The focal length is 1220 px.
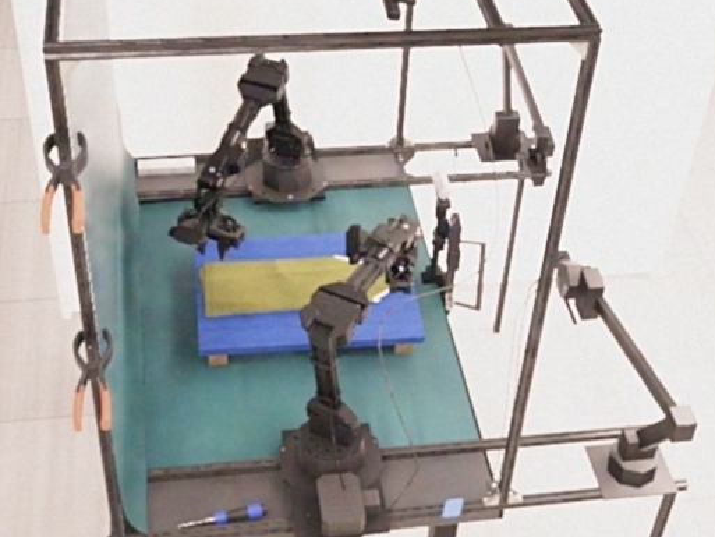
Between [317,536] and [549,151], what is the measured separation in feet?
3.705

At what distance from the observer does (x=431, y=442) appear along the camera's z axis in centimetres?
255.5

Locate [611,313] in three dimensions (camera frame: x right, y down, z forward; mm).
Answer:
(530, 93, 2532)

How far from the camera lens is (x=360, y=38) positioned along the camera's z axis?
5.422 ft

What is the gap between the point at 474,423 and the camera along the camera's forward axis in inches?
102.34

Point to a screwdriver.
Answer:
(257,508)

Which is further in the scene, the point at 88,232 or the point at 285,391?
the point at 285,391

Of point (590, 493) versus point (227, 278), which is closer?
point (590, 493)

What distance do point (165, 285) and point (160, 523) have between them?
678 mm

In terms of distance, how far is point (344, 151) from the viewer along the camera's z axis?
3.275 metres

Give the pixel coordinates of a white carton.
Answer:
(156,166)

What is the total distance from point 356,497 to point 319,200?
3.222 feet

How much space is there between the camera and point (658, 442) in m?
2.313

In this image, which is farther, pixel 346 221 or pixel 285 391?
pixel 346 221

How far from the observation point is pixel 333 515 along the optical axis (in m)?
2.315

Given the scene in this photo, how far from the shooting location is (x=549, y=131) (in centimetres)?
294.1

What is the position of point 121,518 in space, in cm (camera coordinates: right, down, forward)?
(-43.9, 46.5, 229.3)

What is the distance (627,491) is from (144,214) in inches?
54.10

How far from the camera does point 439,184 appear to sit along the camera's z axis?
8.907 ft
